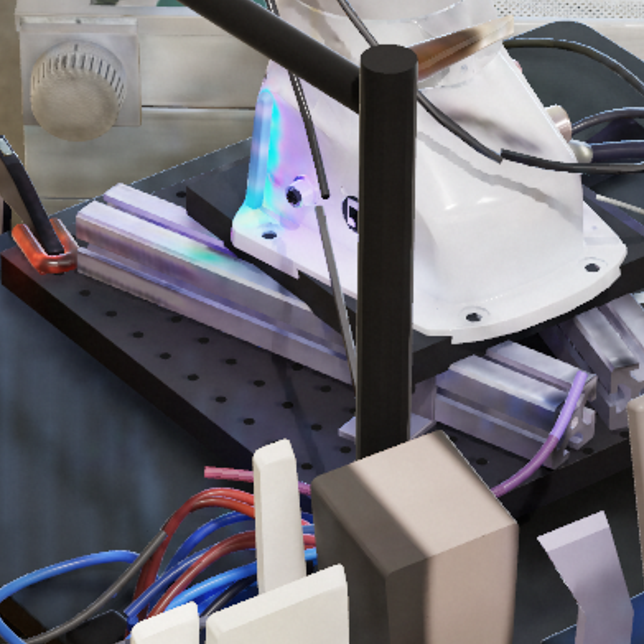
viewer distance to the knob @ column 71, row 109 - 320cm
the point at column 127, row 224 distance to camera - 264cm
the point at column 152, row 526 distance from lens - 251cm
